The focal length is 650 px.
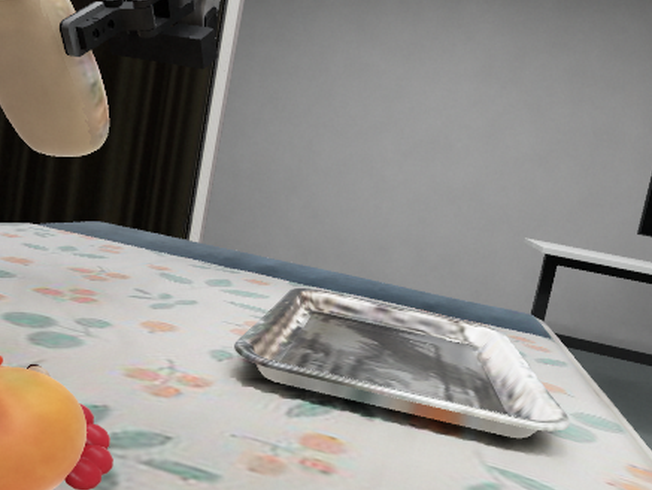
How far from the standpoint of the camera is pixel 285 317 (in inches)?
18.79

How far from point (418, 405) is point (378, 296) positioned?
388 mm

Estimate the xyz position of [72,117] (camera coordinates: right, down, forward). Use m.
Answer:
(-0.164, -0.082, 0.413)

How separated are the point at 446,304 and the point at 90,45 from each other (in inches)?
20.29

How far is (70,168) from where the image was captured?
1.050 metres

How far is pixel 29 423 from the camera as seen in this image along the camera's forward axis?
153 millimetres

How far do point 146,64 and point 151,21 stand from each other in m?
0.727

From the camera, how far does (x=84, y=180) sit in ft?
3.503

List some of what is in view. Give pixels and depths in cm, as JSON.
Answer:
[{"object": "rubber chicken", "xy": [8, 444], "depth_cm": 14.7}, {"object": "silver metal tray", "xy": [440, 362], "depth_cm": 47.9}, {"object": "sauce bottle", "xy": [18, 75], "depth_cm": 40.4}]

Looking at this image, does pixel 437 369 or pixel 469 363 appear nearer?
pixel 437 369

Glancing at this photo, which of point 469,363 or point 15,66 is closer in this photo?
point 15,66

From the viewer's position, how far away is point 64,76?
39.7 cm

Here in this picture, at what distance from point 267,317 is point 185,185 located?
782 mm

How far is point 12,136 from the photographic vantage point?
0.988 m

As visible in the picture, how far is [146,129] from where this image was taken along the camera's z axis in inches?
43.90

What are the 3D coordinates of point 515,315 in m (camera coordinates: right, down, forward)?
(0.225, 0.085, 0.785)

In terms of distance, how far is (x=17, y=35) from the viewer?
1.261ft

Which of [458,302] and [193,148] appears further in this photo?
[193,148]
